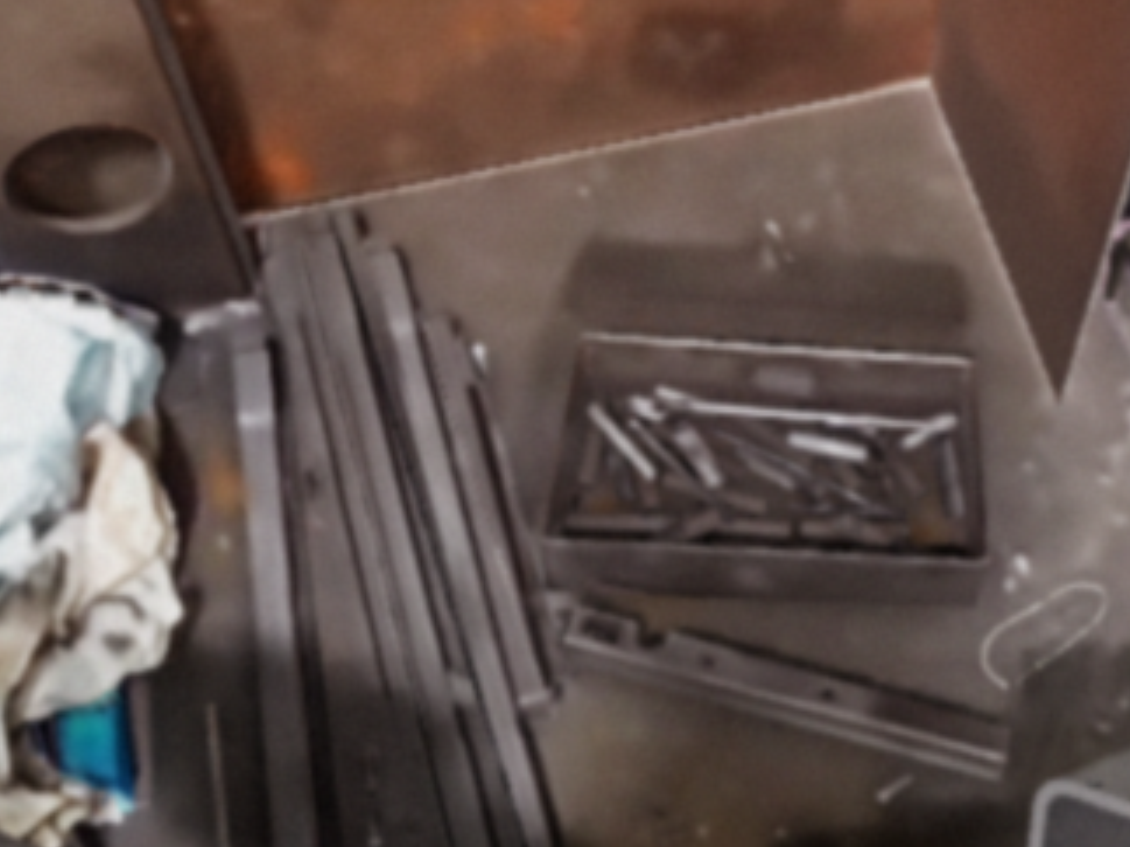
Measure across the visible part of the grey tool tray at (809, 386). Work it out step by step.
Actual span ~ 17.9 cm
Edge pixels: (556, 461), (982, 489)
Span in pixels = sqrt((982 - 556)**2 + (489 - 461)**2) = 427 px
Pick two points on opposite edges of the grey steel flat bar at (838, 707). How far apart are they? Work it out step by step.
Actual span ~ 17.8 cm
Edge pixels: (567, 632), (1007, 755)
Span in pixels = sqrt((1007 - 567)**2 + (755 - 632)**2) = 457 px
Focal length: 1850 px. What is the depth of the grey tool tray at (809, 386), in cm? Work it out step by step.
Depth = focal length * actual span / span in pixels = 1850 * 17.9 / 427 = 77.6 cm
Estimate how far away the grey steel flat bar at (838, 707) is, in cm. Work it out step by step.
Depth = focal length * actual span / span in pixels = 1850 * 17.8 / 457 = 72.1 cm
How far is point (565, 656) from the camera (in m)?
0.760
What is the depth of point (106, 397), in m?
0.783
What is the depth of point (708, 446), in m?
0.805
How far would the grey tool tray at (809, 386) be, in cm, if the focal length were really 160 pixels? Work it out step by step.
Depth = focal length * actual span / span in pixels = 160 * 17.9 / 427 = 6.7 cm
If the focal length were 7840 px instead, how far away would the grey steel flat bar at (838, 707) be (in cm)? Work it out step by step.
Depth = focal length * actual span / span in pixels = 7840 * 17.8 / 457 = 305.4 cm
